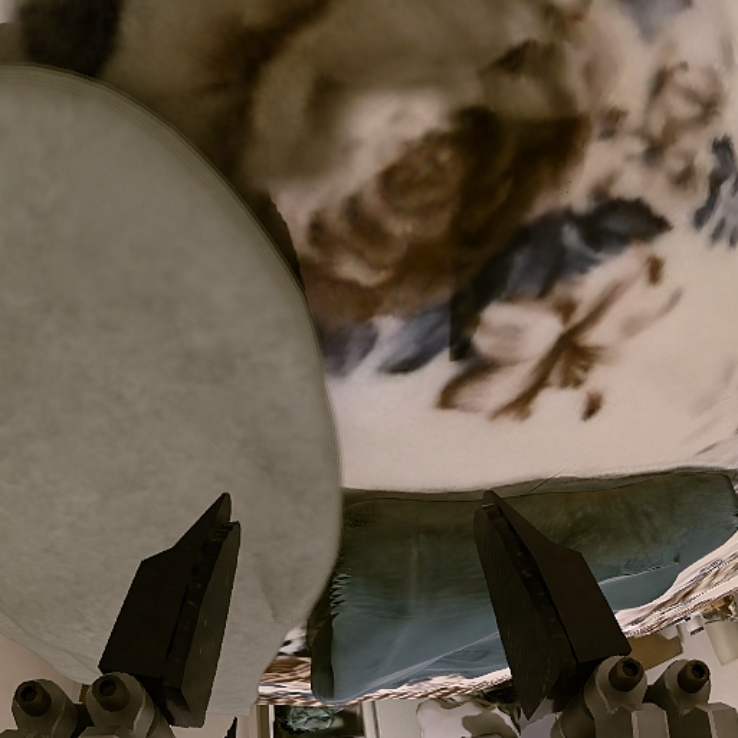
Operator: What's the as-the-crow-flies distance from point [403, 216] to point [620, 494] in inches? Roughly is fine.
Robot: approximately 7 inches
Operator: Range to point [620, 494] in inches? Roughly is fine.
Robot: approximately 8 inches
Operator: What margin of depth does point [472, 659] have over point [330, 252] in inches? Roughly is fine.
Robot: approximately 8 inches
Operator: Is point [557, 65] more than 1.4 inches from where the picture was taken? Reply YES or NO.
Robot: YES
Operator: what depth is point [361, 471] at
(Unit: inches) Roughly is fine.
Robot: approximately 7 inches
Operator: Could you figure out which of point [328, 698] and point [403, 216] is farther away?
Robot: point [328, 698]
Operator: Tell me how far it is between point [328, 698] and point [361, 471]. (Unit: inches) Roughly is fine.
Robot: approximately 6 inches
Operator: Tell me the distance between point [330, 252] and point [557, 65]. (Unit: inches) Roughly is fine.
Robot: approximately 3 inches
